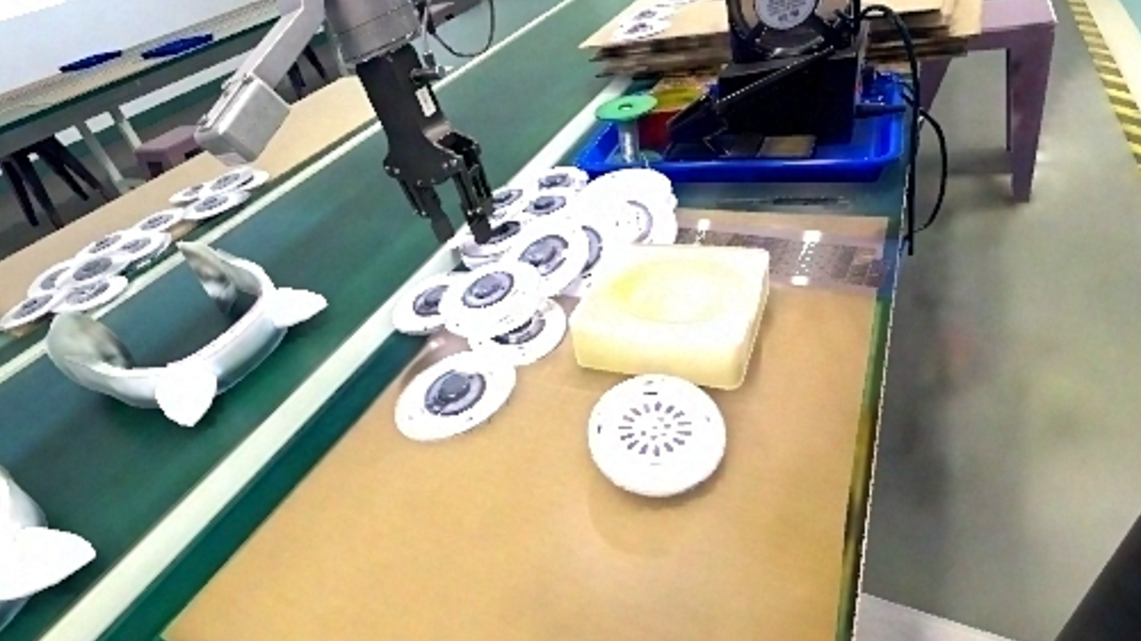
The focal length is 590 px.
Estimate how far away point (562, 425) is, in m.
0.41
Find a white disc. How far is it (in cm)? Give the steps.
Pixel: (672, 434)
Endpoints: (588, 435), (725, 435)
Span in pixels = 725 − 588 = 137 px
Physical span ≈ 8.3 cm
Distance = focal length × physical span ÷ span in pixels = 590 × 8.3 ÷ 137 = 35.7 cm
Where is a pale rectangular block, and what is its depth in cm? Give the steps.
Pixel: (706, 299)
Endpoints: (585, 294), (759, 321)
Span in pixels = √((759 − 585)² + (321 − 294)²) = 176 px
Physical span ≈ 12.5 cm
Distance = focal length × physical span ÷ span in pixels = 590 × 12.5 ÷ 176 = 41.9 cm
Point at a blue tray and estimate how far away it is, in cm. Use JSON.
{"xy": [881, 140], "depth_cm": 61.6}
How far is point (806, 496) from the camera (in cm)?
32.7
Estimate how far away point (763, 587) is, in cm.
29.4
